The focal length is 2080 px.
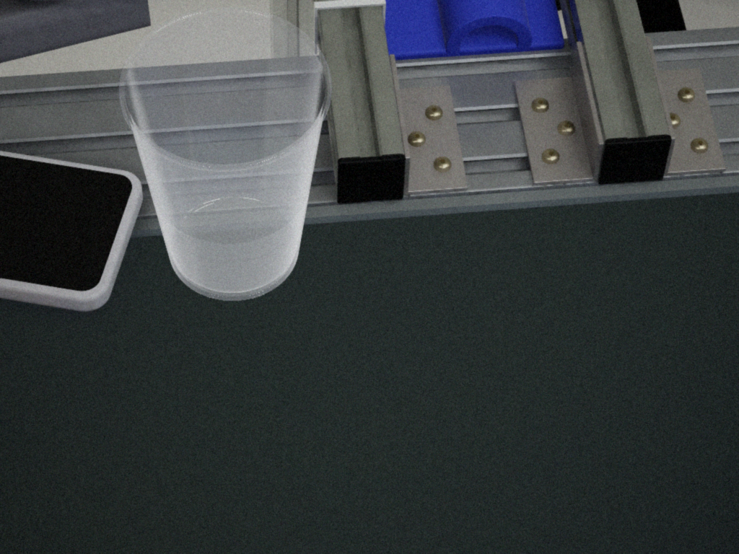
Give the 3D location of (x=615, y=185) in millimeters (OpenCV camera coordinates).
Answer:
(114, -42, 964)

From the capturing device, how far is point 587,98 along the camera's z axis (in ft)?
3.14

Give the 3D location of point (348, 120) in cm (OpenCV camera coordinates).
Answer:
(-1.0, -7.1, 94.2)

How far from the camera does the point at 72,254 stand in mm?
913

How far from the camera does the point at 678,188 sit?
3.164 ft

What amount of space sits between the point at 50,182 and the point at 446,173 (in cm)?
18.0

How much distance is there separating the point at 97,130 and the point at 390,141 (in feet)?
0.47

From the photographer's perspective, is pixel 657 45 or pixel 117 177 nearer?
pixel 117 177

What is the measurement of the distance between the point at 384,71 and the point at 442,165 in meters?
0.05

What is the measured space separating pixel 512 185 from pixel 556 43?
88mm

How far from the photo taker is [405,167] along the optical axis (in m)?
0.94

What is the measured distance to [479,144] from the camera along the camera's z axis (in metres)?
0.97

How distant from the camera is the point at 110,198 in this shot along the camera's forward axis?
0.93m

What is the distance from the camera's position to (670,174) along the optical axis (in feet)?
3.17

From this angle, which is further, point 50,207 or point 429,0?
point 429,0

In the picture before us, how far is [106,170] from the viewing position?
0.94 meters

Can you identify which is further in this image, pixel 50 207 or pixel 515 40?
pixel 515 40

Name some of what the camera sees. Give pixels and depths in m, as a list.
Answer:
- cup (230, 161): 0.896 m
